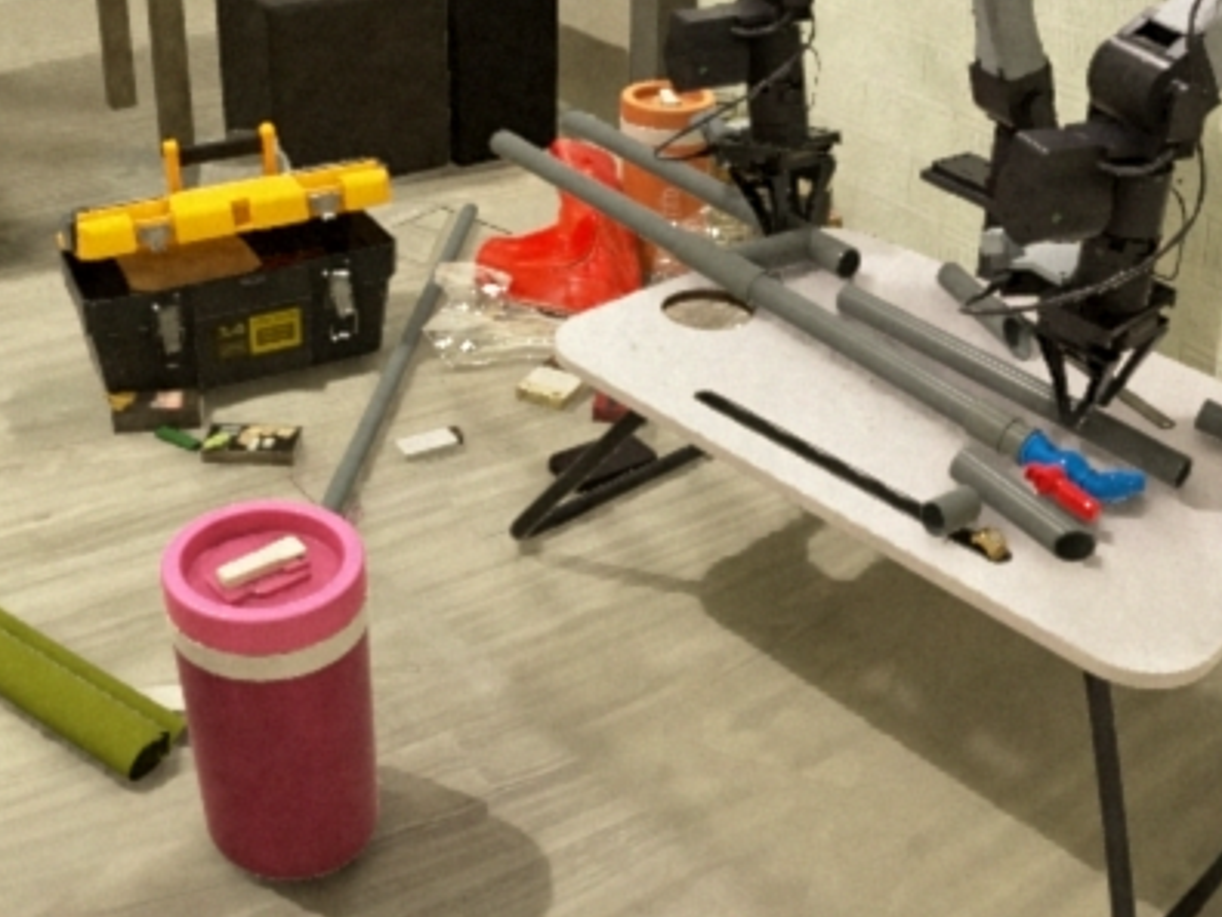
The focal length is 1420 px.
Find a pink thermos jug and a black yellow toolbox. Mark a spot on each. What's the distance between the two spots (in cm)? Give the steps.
Pink thermos jug: at (303, 788), depth ≈ 89.8 cm
Black yellow toolbox: at (260, 328), depth ≈ 156.8 cm
Offset across the image ≈ 30.5 cm
Depth offset = 156.8 − 89.8 = 67.0 cm
Distance = √(offset across the image² + depth offset²) = √(30.5² + 67.0²) = 73.6 cm
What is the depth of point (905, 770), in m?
1.018
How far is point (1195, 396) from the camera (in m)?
1.034
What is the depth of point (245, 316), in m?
1.553
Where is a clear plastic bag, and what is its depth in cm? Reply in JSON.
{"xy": [467, 316], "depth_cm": 169.7}
